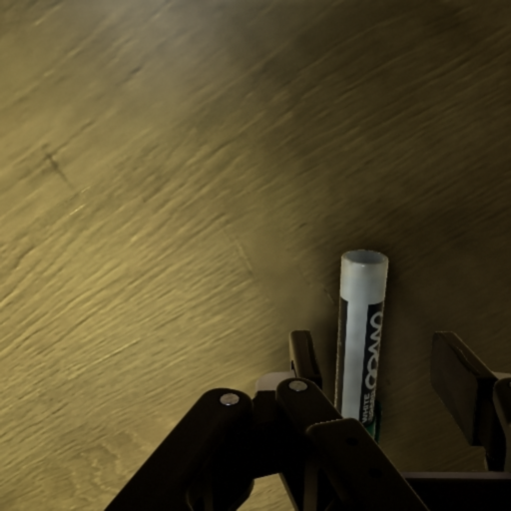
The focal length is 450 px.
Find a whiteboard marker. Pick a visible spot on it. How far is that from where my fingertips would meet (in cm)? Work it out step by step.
Where the fingertips would meet: at (368, 351), depth ≈ 16.6 cm
Whiteboard marker: at (362, 305), depth ≈ 17.4 cm
Ahead = object depth − fingertip depth = 17.4 − 16.6 = 0.8 cm
Right of the fingertips ≈ 0.0 cm
Down from the fingertips ≈ -1.6 cm
Straight-line distance = √(ahead² + right² + down²) = √(0.8² + 0.0² + (-1.6)²) = 1.8 cm
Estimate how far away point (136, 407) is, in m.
0.22
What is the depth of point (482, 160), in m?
0.17
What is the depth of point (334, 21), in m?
0.16
